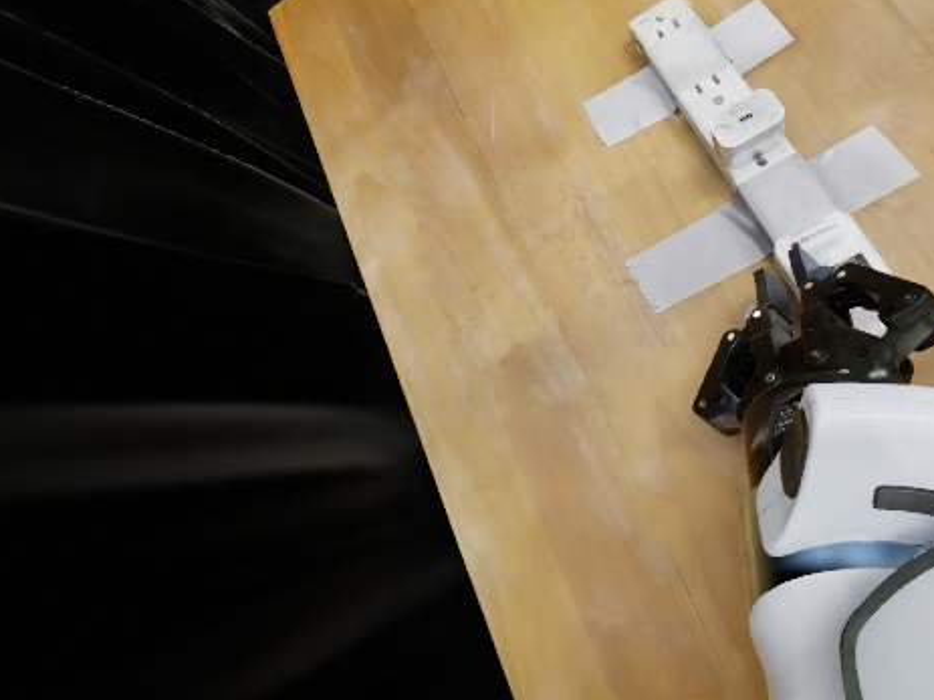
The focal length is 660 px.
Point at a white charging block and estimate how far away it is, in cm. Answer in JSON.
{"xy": [735, 126], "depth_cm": 42.7}
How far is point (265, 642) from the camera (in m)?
0.40
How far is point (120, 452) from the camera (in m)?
0.36
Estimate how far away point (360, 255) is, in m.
0.63
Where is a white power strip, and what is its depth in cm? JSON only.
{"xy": [713, 89], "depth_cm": 48.1}
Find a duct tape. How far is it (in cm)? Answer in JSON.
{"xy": [672, 265], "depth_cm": 49.4}
